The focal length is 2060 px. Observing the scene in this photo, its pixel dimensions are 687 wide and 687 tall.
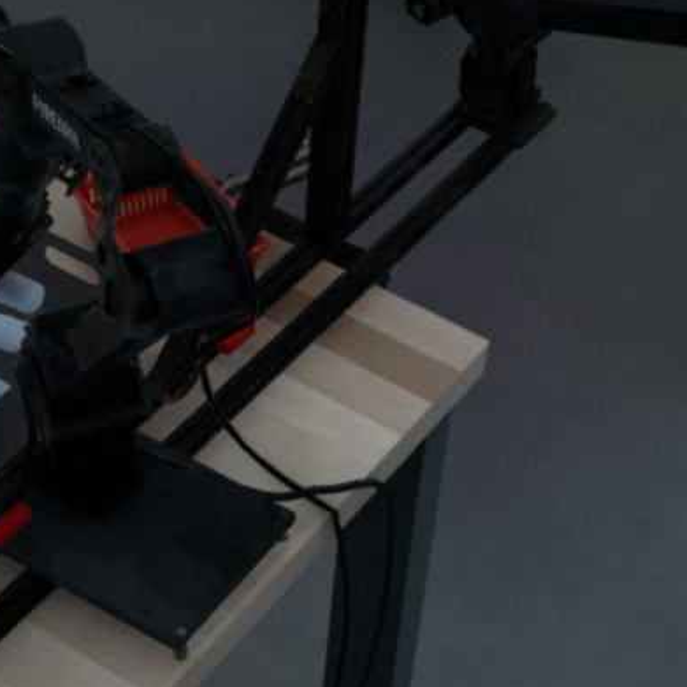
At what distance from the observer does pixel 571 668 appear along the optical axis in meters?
2.553

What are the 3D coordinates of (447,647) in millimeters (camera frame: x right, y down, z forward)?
(129, 378, 2563)

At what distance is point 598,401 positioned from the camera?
290.3cm

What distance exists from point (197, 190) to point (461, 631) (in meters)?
1.444

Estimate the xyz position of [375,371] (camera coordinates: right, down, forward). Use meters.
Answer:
(0.026, 0.023, 1.715)

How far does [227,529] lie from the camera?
154.2cm

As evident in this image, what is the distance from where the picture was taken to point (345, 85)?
5.550 ft

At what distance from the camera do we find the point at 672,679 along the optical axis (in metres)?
2.552

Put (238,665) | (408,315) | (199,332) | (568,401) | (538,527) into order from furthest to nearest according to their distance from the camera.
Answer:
(568,401)
(538,527)
(238,665)
(408,315)
(199,332)

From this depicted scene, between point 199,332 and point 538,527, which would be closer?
point 199,332

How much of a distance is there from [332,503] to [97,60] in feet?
6.377

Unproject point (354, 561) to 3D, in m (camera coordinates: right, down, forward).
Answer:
(0.010, 0.201, 1.900)

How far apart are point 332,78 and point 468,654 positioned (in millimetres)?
1080

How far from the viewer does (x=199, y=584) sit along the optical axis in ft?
4.928

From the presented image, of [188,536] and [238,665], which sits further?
[238,665]

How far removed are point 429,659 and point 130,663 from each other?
1114 millimetres

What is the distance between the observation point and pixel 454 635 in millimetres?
2578

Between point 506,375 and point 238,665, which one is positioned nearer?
point 238,665

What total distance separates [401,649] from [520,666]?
632 millimetres

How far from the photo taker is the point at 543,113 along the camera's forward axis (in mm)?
1949

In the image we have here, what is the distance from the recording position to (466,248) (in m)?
3.126

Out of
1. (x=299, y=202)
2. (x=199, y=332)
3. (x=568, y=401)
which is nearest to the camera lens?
(x=199, y=332)

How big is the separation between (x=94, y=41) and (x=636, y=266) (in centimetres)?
99.9
